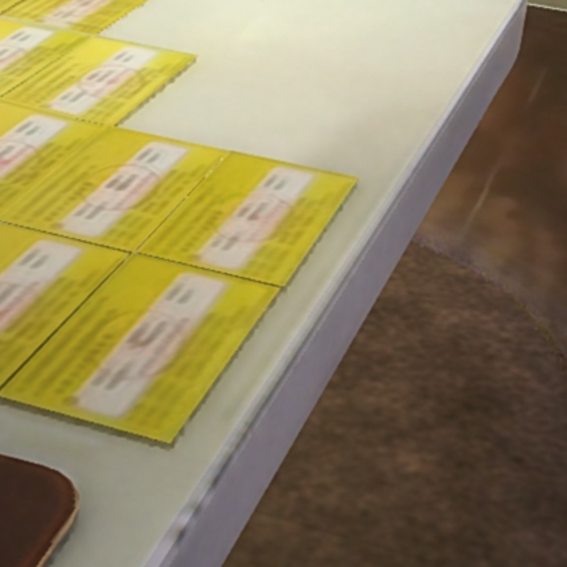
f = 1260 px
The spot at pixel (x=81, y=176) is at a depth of 48.7 cm.
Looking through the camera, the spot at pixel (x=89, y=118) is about 53.2 cm away.
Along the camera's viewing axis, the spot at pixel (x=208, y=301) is 41.5 cm out.
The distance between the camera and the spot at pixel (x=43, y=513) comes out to 32.2 cm.
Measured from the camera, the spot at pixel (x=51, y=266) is 42.8 cm away.
